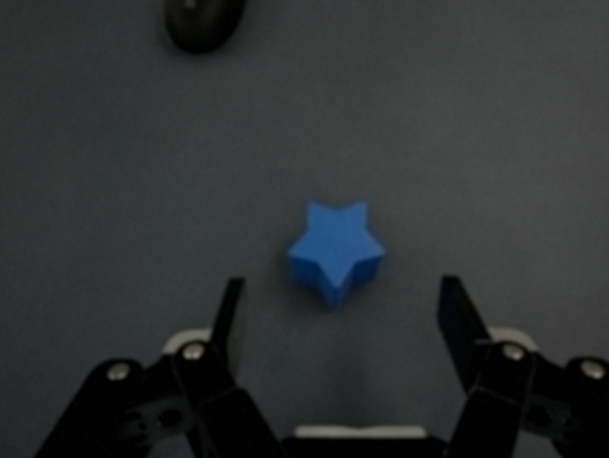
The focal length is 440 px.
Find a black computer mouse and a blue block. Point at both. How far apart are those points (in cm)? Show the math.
Black computer mouse: pixel (206, 10), depth ≈ 29.5 cm
Blue block: pixel (327, 267), depth ≈ 19.4 cm
Difference across the image ≈ 17.2 cm
Depth difference = 29.5 - 19.4 = 10.1 cm
Straight-line distance = √(difference across the image² + depth difference²) = √(17.2² + 10.1²) = 19.9 cm
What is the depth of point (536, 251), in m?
0.241
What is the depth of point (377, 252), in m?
0.197
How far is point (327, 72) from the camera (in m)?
0.304
